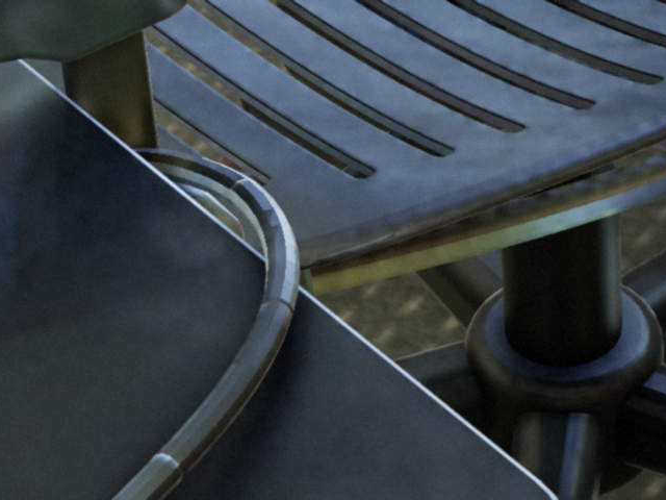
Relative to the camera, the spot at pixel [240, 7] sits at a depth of 112 centimetres.
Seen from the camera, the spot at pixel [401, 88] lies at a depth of 107 centimetres.
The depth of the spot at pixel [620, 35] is 109 centimetres.
